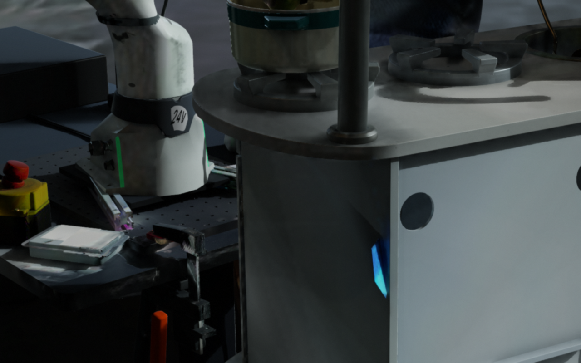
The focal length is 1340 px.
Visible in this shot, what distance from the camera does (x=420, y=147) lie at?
43.56 inches

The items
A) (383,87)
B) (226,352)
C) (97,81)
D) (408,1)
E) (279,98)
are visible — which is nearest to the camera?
(279,98)

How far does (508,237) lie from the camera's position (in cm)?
119.6

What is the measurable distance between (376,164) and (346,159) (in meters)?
0.04

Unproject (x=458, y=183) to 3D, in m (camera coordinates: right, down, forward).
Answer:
(0.144, 0.002, 1.151)

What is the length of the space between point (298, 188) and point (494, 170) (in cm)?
19.3

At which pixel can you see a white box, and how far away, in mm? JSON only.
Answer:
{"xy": [94, 244], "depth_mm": 1775}

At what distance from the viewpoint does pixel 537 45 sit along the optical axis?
1467mm

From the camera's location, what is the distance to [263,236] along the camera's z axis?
134.6cm

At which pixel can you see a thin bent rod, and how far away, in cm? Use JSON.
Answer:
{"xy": [540, 2], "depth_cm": 147.7}

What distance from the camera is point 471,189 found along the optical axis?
3.805 ft

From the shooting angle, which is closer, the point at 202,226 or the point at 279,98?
the point at 279,98

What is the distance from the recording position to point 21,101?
242.0cm

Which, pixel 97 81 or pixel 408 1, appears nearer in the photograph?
pixel 97 81

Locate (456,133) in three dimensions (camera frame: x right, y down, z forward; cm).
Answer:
(13.9, -4.0, 112.0)

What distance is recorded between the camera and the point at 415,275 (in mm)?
1158

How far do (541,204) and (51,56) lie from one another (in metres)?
1.49

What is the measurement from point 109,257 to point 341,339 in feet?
2.04

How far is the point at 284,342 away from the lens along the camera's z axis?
1.34 meters
